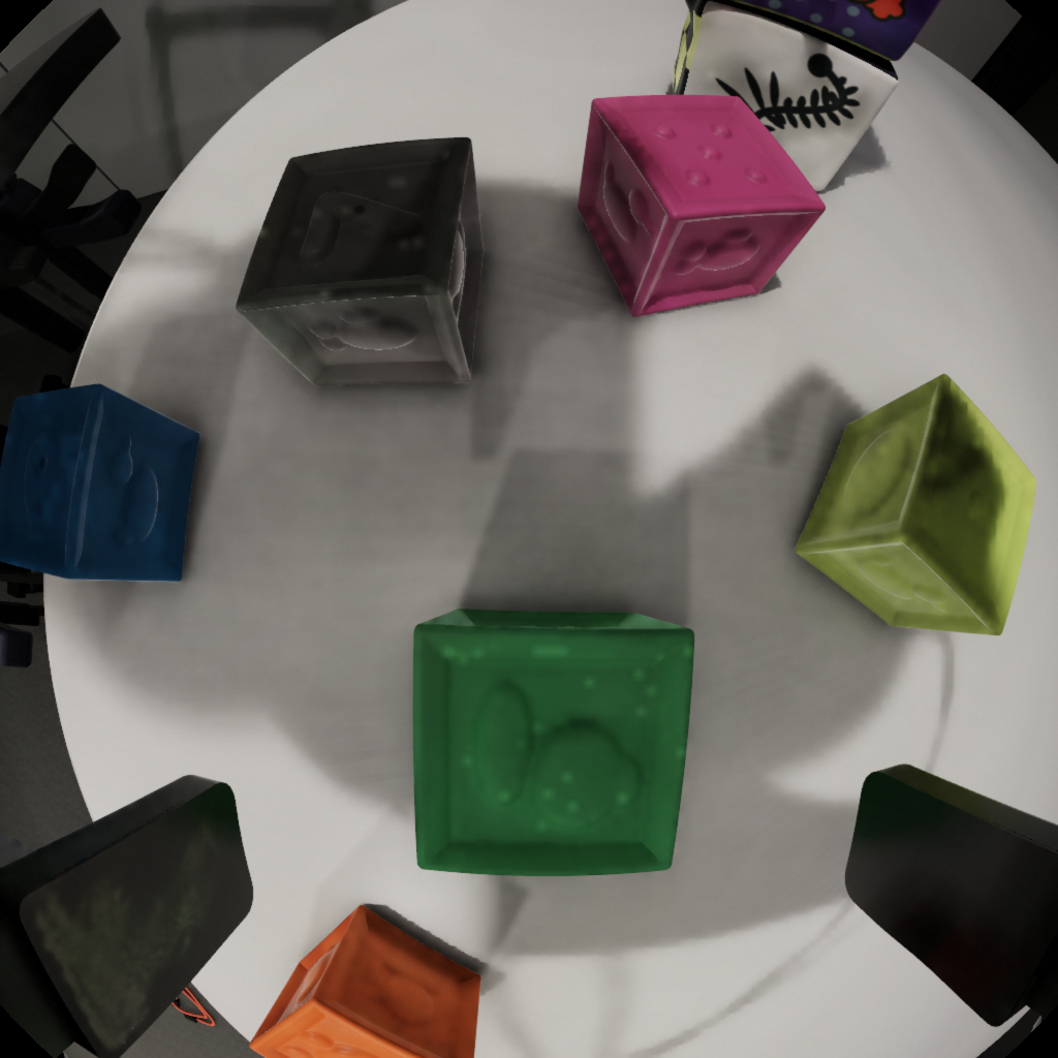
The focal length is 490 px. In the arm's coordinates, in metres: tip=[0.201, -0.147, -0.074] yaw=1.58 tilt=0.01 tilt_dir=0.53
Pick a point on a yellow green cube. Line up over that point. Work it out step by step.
Yellow green cube: at (905, 503)
Where the gripper would land: (548, 773)
Offset right in the picture ≈ 0.089 m
Offset up in the picture ≈ 0.054 m
Picture right, in the arm's axes = (cos(yaw), sin(yaw)) = (cos(1.58), sin(1.58)) = (-0.009, 1.000)
Picture up, in the arm's axes = (-sin(yaw), cos(yaw)) = (-1.000, -0.009)
Move = offset right × picture right + offset up × picture up = 0.089 × (-0.009, 1.000) + 0.054 × (-1.000, -0.009) = (-0.055, 0.089) m
Target = tip + move = (0.201, -0.147) + (-0.055, 0.089) = (0.146, -0.058) m
Length of the move = √((-0.055)² + 0.089²) = 0.105 m
Lined up to begin with (within 0.02 m)? 0.105 ≥ 0.02, so no
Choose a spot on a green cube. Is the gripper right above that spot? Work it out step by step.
Green cube: at (534, 706)
Where the gripper would land: (548, 773)
Offset right in the picture ≈ -0.003 m
Offset up in the picture ≈ 0.013 m
Picture right, in the arm's axes = (cos(yaw), sin(yaw)) = (cos(1.58), sin(1.58)) = (-0.009, 1.000)
Picture up, in the arm's axes = (-sin(yaw), cos(yaw)) = (-1.000, -0.009)
Move = offset right × picture right + offset up × picture up = -0.003 × (-0.009, 1.000) + 0.013 × (-1.000, -0.009) = (-0.013, -0.003) m
Target = tip + move = (0.201, -0.147) + (-0.013, -0.003) = (0.188, -0.150) m
Length of the move = √((-0.013)² + (-0.003)²) = 0.013 m
Lined up (within 0.02 m)? 0.013 < 0.02, so yes
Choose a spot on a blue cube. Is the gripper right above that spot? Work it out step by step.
Blue cube: at (94, 509)
Where the gripper would land: (548, 773)
Offset right in the picture ≈ -0.127 m
Offset up in the picture ≈ 0.053 m
Picture right, in the arm's axes = (cos(yaw), sin(yaw)) = (cos(1.58), sin(1.58)) = (-0.009, 1.000)
Picture up, in the arm's axes = (-sin(yaw), cos(yaw)) = (-1.000, -0.009)
Move = offset right × picture right + offset up × picture up = -0.127 × (-0.009, 1.000) + 0.053 × (-1.000, -0.009) = (-0.052, -0.127) m
Target = tip + move = (0.201, -0.147) + (-0.052, -0.127) = (0.149, -0.274) m
Length of the move = √((-0.052)² + (-0.127)²) = 0.137 m
Lined up (within 0.02 m)? 0.137 ≥ 0.02, so no
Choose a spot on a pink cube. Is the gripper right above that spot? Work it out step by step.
Pink cube: at (706, 236)
Where the gripper would land: (548, 773)
Offset right in the picture ≈ 0.045 m
Offset up in the picture ≈ 0.132 m
Picture right, in the arm's axes = (cos(yaw), sin(yaw)) = (cos(1.58), sin(1.58)) = (-0.009, 1.000)
Picture up, in the arm's axes = (-sin(yaw), cos(yaw)) = (-1.000, -0.009)
Move = offset right × picture right + offset up × picture up = 0.045 × (-0.009, 1.000) + 0.132 × (-1.000, -0.009) = (-0.132, 0.044) m
Target = tip + move = (0.201, -0.147) + (-0.132, 0.044) = (0.069, -0.103) m
Length of the move = √((-0.132)² + 0.044²) = 0.139 m
Lined up (within 0.02 m)? 0.139 ≥ 0.02, so no
